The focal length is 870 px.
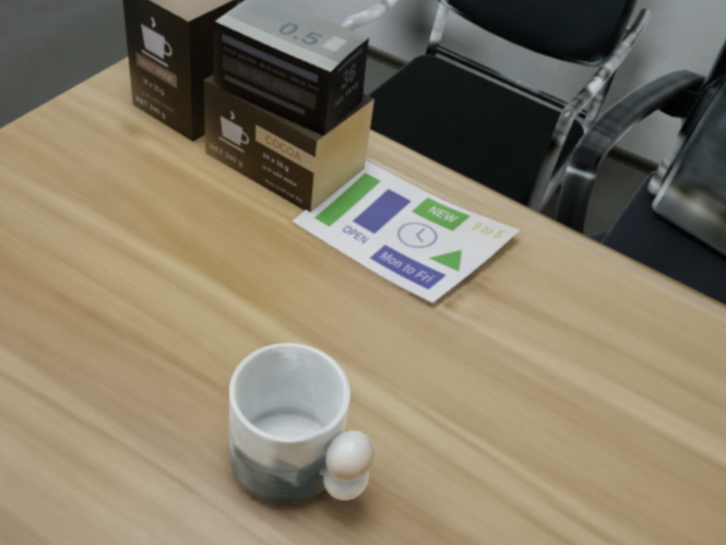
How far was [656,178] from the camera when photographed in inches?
59.56

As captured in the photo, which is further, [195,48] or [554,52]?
[554,52]

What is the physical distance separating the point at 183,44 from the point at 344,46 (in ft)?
0.589

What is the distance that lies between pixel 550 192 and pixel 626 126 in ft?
1.259

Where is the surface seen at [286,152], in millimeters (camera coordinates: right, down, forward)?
(-78, -123, 894)

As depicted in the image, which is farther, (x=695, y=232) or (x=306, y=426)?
(x=695, y=232)

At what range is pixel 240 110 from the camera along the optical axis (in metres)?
0.901

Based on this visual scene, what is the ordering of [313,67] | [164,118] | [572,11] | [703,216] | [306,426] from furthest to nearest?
[572,11]
[703,216]
[164,118]
[313,67]
[306,426]

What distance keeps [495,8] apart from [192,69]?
40.93 inches

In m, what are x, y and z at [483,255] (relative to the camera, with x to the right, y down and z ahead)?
(0.123, -0.018, 0.895)

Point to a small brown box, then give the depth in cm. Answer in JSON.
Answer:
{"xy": [227, 118], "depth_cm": 92.0}

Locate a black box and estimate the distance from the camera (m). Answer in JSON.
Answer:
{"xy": [306, 54], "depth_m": 0.827}

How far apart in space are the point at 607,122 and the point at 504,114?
487 mm

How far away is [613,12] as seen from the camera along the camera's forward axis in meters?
1.675

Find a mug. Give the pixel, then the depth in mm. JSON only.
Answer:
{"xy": [310, 443], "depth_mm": 631}

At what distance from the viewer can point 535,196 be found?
1.601m

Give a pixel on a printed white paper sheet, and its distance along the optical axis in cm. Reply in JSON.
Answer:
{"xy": [385, 214], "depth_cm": 93.7}

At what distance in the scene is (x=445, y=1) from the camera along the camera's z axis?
1.836 m

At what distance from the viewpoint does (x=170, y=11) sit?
0.889 m

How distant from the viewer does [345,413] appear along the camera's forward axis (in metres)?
0.647

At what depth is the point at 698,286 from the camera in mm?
1403
